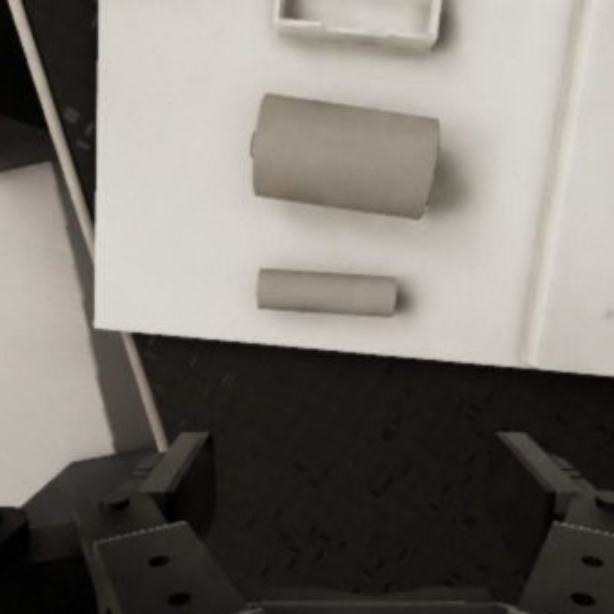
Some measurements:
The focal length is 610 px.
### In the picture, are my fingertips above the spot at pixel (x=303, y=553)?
yes

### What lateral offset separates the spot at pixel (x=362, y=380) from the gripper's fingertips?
0.8 centimeters to the right

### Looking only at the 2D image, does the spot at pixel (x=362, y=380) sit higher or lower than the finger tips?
higher

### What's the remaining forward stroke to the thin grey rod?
8.0 centimeters

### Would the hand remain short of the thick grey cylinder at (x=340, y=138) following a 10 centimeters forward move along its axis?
no

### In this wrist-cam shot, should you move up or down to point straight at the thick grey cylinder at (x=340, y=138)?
up

